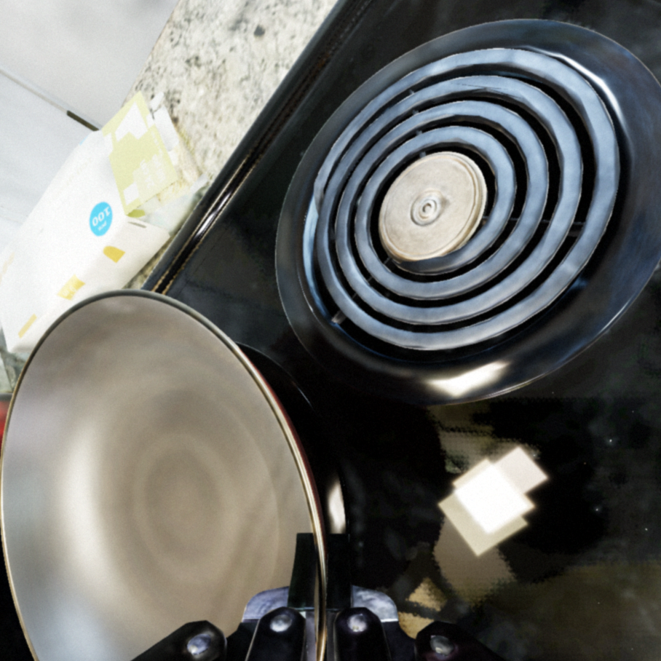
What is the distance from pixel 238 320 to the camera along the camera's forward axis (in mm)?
258

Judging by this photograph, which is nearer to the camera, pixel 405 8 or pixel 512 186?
pixel 512 186

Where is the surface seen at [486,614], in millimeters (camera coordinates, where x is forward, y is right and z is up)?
(154, 71, -129)

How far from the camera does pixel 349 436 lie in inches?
7.96

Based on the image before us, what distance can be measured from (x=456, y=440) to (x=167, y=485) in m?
0.15

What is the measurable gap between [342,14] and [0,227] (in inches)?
36.05

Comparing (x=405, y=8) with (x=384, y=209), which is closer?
(x=384, y=209)

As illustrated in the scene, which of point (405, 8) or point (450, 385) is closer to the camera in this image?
point (450, 385)

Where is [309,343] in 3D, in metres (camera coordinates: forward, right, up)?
(0.223, -0.012, -0.011)

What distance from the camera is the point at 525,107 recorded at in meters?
0.18

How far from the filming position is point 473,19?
0.21m

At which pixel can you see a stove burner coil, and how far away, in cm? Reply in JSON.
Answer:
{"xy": [434, 188], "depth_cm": 19.2}

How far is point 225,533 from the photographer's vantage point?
0.17 m

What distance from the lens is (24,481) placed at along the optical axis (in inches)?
8.23

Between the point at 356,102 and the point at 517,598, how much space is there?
267 millimetres

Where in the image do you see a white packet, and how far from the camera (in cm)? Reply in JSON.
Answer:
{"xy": [52, 255], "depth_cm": 39.8}

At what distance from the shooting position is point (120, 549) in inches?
8.11

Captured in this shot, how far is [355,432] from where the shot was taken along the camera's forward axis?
0.20 metres

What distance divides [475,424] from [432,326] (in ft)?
0.23
